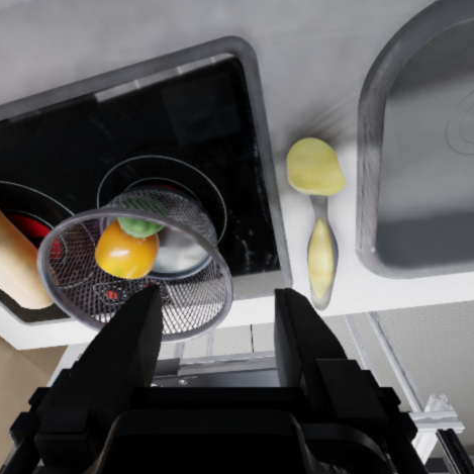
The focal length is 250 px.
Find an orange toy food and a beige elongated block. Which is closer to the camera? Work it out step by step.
Orange toy food: at (123, 247), depth ≈ 14.7 cm
Beige elongated block: at (21, 281), depth ≈ 17.4 cm
Depths: 14.7 < 17.4
Closer to the camera: orange toy food
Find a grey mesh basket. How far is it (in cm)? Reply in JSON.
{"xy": [188, 231], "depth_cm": 11.8}
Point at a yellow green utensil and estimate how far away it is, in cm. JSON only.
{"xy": [316, 167], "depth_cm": 13.4}
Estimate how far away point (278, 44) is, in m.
0.12
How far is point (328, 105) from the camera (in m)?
0.14
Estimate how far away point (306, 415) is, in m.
0.06
